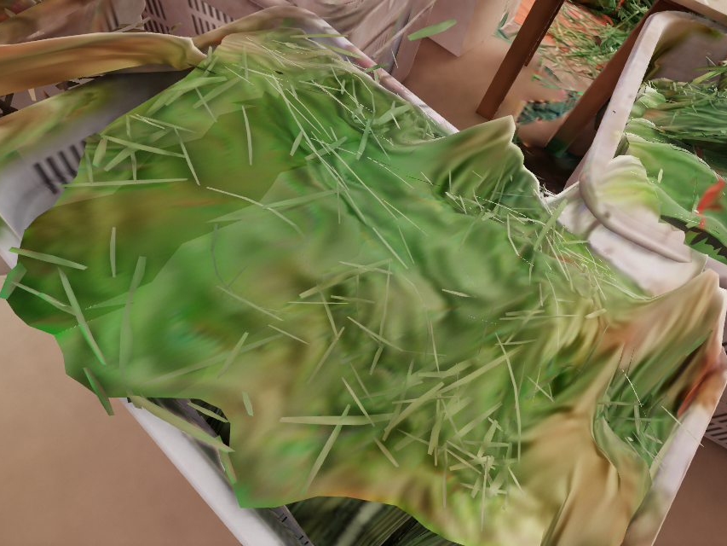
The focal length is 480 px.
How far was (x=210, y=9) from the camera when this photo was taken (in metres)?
0.732

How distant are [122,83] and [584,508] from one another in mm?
564

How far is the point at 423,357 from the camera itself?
1.220 feet

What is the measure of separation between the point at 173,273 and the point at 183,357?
0.069 m

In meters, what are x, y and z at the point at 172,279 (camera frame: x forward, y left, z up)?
(0.373, 0.147, -0.005)

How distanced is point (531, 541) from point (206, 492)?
0.696 feet

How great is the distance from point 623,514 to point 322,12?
0.654m

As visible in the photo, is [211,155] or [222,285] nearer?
[222,285]

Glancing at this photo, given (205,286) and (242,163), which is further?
(242,163)

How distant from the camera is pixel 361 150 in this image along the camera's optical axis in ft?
1.512

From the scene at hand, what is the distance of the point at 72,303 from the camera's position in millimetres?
353

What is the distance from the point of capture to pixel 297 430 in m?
0.331

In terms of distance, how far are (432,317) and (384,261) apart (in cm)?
6.0

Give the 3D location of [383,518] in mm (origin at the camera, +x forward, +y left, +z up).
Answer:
(366, -16, -188)

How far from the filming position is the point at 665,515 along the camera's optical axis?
358 millimetres

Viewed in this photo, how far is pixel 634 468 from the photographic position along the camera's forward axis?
35.6cm

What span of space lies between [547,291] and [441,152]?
17.0 centimetres

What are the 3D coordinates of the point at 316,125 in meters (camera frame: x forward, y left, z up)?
(0.471, 0.046, 0.145)

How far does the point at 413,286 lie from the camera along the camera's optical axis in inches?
15.63

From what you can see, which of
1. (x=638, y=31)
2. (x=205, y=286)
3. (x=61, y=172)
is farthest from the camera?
(x=638, y=31)

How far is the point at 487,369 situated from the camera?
0.359 m

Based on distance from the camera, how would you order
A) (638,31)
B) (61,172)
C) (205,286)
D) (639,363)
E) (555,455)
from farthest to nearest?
1. (638,31)
2. (61,172)
3. (639,363)
4. (205,286)
5. (555,455)

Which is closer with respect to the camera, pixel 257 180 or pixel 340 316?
pixel 340 316
